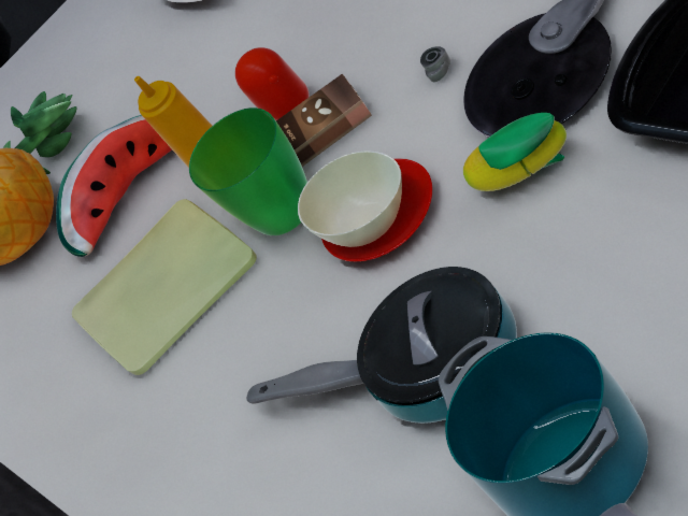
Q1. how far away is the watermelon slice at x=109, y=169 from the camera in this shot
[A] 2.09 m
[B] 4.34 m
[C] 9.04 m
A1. A

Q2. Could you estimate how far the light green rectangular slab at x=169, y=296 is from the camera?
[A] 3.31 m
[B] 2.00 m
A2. B

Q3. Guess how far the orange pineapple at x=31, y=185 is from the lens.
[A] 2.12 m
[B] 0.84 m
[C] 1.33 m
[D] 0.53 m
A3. A

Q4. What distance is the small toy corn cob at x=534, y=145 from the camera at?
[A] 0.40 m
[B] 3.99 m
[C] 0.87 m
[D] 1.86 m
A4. D

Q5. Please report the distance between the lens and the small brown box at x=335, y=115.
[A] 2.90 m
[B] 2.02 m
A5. B

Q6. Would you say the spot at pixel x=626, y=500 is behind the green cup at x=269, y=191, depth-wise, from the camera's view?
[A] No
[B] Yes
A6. A

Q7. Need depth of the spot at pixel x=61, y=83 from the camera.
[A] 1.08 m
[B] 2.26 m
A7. B

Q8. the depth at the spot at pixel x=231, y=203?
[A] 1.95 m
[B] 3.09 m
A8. A

